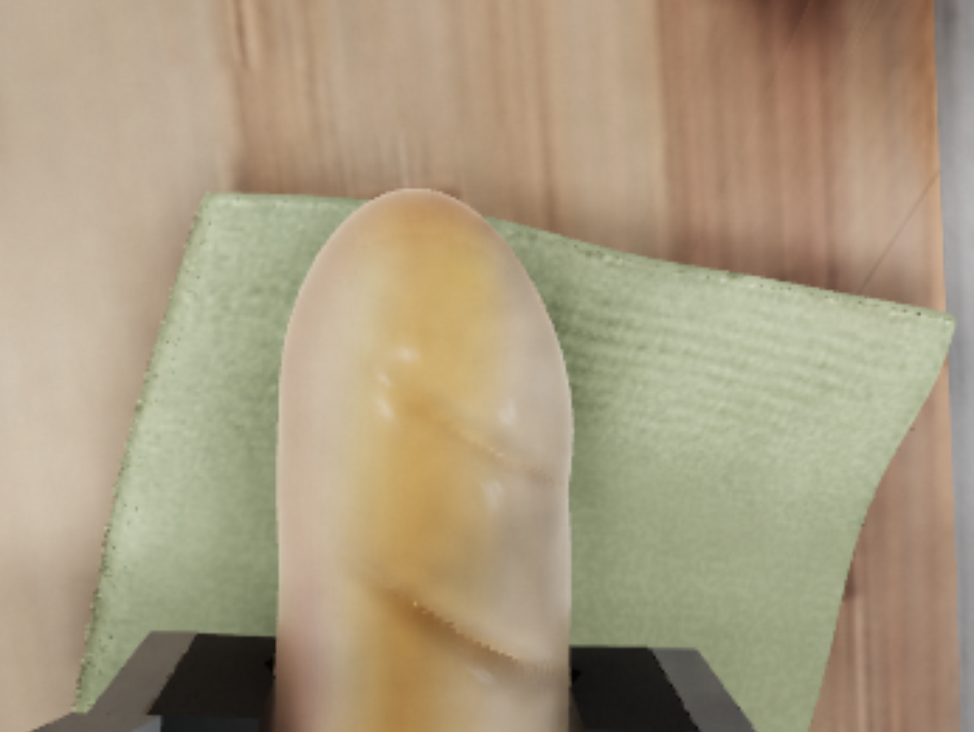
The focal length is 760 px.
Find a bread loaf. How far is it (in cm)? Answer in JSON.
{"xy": [429, 713], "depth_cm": 6.1}
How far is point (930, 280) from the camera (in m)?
0.121
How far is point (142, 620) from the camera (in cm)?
9.3
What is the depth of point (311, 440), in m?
0.062
